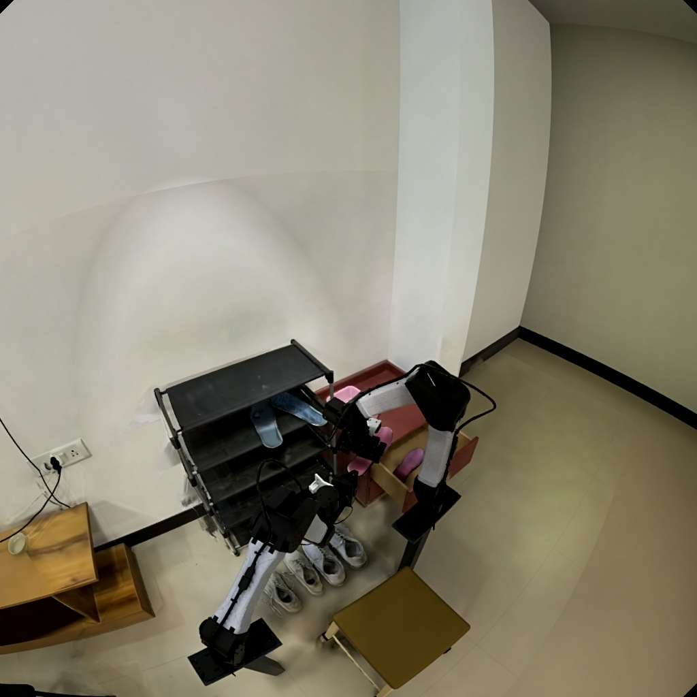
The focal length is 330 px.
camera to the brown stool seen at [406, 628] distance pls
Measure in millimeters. about 625 millimetres
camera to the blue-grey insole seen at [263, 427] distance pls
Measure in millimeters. about 1108 millimetres
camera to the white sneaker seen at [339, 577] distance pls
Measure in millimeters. about 1066 millimetres
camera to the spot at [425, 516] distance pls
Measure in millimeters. about 790 millimetres
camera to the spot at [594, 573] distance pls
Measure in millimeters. about 979 millimetres
